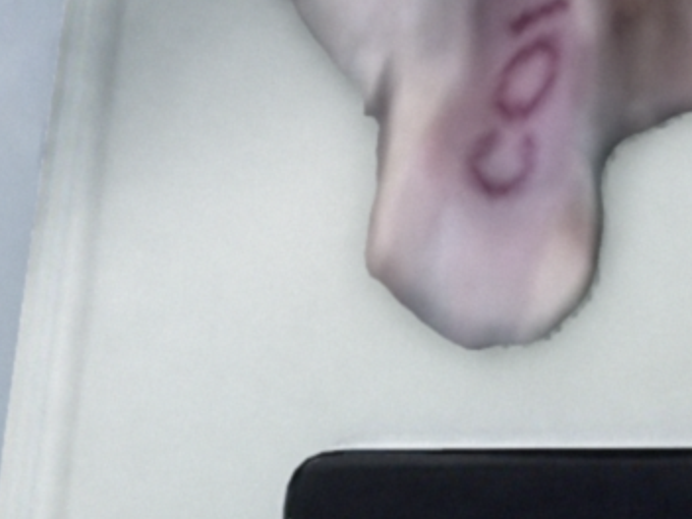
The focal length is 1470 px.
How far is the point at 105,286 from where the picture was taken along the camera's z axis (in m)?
0.349

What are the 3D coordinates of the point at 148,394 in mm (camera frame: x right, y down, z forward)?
(-45, 31, 336)

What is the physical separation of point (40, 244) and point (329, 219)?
0.070 m

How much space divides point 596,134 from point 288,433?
9.9 centimetres

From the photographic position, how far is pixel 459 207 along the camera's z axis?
0.321m

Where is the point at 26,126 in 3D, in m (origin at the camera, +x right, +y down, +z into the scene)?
(-0.289, -0.120, 1.325)

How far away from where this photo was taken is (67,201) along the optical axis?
35.9 centimetres

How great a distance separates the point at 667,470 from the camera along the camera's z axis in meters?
0.306

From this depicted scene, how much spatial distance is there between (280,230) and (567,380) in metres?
0.077

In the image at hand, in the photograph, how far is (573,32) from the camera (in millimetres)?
335

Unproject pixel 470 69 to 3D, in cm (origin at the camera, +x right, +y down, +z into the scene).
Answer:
(2.9, -4.5, 34.6)

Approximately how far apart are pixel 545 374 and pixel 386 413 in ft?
0.120

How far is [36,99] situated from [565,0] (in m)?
1.055

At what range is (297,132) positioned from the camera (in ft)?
1.191

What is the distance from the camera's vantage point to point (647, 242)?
0.340 metres

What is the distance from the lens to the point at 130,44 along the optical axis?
0.380m

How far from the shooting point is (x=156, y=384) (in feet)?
1.104
